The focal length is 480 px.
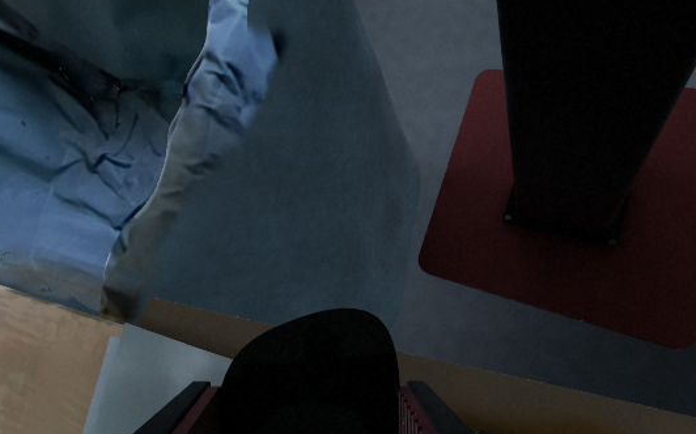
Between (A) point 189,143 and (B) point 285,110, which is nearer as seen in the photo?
(A) point 189,143

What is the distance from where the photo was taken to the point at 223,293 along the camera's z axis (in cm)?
45.3

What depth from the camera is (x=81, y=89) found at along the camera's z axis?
0.893 meters

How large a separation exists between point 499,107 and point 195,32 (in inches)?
25.28

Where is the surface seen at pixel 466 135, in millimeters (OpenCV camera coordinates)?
(250, -174, 1034)

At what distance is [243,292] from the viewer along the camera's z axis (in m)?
0.488

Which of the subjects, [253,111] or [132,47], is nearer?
[253,111]

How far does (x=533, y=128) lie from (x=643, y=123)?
0.375 ft

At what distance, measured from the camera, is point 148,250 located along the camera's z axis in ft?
1.192

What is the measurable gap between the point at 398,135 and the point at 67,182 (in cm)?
62.5

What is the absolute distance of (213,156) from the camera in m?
0.390

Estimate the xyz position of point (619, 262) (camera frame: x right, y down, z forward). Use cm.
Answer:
(47.4, 7.9, 87.2)

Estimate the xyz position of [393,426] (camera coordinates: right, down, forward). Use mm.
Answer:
(11, 52, 120)

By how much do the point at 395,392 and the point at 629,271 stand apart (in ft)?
2.894

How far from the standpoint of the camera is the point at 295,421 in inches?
4.62

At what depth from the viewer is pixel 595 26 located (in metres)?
0.386

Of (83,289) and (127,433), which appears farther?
(83,289)

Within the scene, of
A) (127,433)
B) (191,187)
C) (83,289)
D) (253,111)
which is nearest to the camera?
(127,433)

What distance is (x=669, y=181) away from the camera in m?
0.882

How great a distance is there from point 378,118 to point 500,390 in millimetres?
561

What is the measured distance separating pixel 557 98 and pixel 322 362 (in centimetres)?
46.9

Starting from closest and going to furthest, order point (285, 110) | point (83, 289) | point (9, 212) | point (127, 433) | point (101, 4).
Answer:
point (127, 433), point (285, 110), point (101, 4), point (83, 289), point (9, 212)

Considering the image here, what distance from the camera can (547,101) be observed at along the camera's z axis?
20.20 inches
